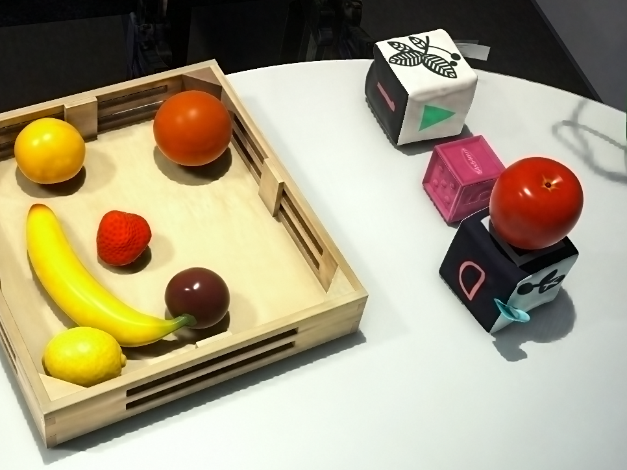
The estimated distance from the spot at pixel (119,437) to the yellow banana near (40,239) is 18.2 centimetres.
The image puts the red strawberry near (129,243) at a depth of 96.6 centimetres.
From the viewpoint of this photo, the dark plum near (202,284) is 93.3 centimetres away.
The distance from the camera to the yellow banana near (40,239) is 95.6 centimetres.
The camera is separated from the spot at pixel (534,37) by 244.4 centimetres.
